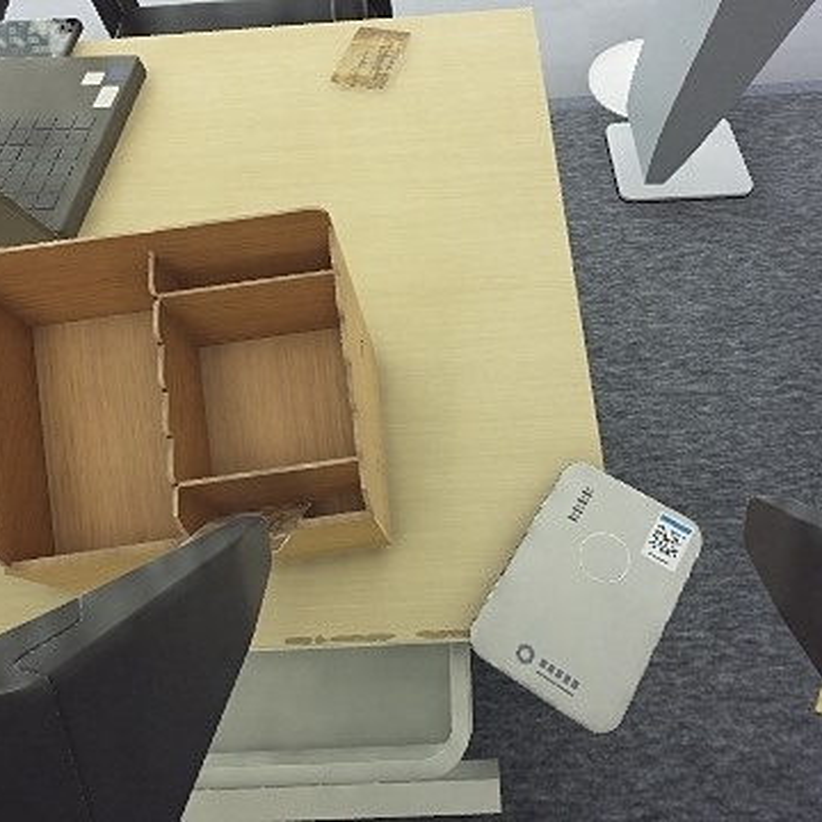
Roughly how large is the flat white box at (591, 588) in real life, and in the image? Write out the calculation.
True size ≈ 12.2 cm
Endpoints: (535, 693), (643, 494)
Apparent size = sqrt((643 - 535)^2 + (693 - 494)^2) = 226 px
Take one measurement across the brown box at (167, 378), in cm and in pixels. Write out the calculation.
True size ≈ 15.6 cm
Endpoints: (147, 228), (189, 536)
Apparent size = sqrt((189 - 147)^2 + (536 - 228)^2) = 311 px
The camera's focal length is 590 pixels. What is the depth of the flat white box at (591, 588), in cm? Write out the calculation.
Distance = focal length * true size / apparent size = 590 * 12.2 / 226 = 31.8 cm
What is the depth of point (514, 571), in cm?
32.3
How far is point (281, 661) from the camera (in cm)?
45.3
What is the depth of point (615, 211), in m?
1.404
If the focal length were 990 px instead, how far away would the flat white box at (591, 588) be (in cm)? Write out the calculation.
Distance = focal length * true size / apparent size = 990 * 12.2 / 226 = 53.4 cm
